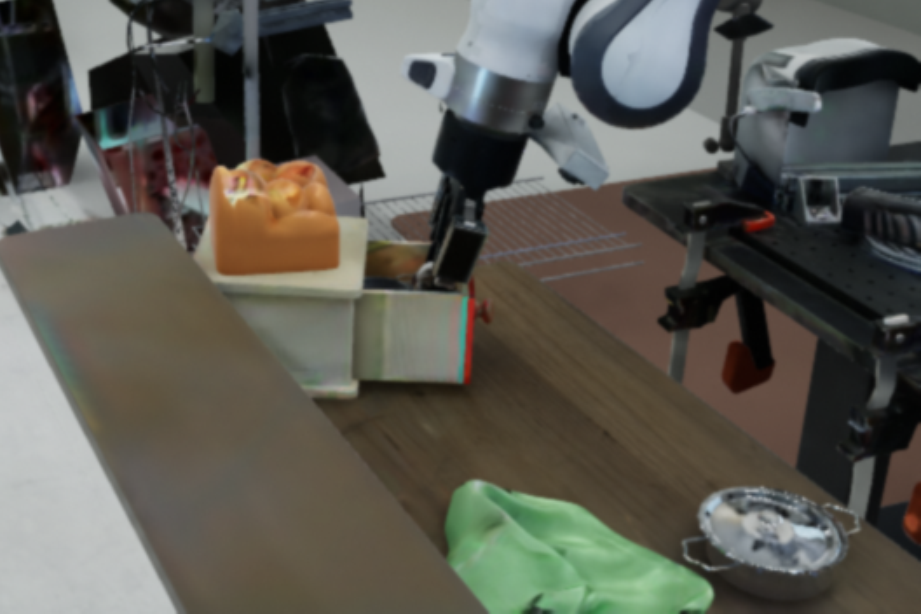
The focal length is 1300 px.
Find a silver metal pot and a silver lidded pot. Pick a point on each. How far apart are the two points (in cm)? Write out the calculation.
Silver metal pot: at (817, 581), depth ~ 89.8 cm
Silver lidded pot: at (761, 513), depth ~ 92.6 cm
Offset in the image plane ~ 5.0 cm
Depth offset = 92.6 - 89.8 = 2.8 cm
Distance = sqrt(offset in the image plane**2 + depth offset**2) = sqrt(5.0**2 + 2.8**2) = 5.7 cm
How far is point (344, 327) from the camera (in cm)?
111.3
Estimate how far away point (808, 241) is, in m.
1.274
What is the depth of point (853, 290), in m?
1.177
